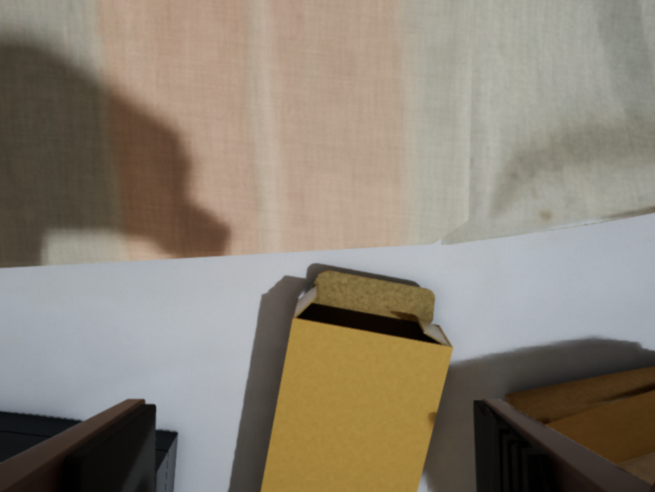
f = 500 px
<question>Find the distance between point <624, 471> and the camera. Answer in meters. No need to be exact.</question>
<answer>roughly 0.07 meters</answer>
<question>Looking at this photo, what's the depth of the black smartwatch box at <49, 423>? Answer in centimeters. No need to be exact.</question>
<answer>roughly 35 centimeters</answer>
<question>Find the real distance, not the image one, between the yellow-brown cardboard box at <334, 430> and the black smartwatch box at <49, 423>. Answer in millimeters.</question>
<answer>roughly 203 millimeters</answer>
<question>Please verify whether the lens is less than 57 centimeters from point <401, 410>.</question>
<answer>yes</answer>
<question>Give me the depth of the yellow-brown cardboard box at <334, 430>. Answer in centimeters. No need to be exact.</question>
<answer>roughly 32 centimeters</answer>
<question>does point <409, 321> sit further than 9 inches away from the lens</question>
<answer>yes</answer>
